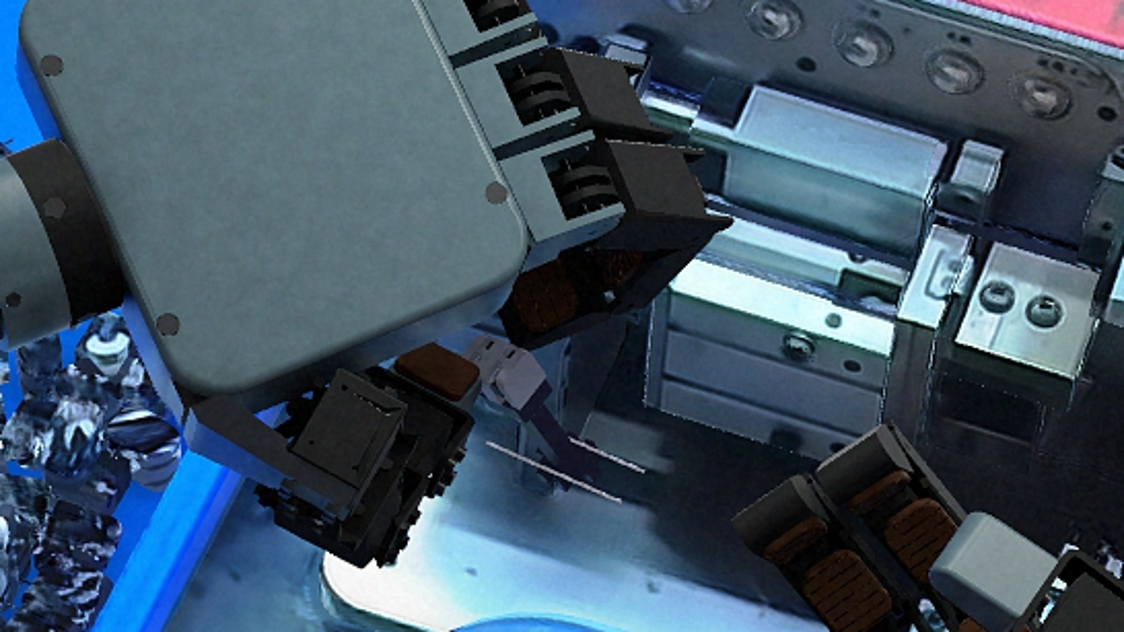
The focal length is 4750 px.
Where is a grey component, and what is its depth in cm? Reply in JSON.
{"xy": [556, 451], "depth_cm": 120.8}
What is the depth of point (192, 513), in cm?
140.7
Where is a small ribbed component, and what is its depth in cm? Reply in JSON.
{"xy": [68, 470], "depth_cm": 147.3}
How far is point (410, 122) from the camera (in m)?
1.097
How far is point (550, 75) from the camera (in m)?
1.115
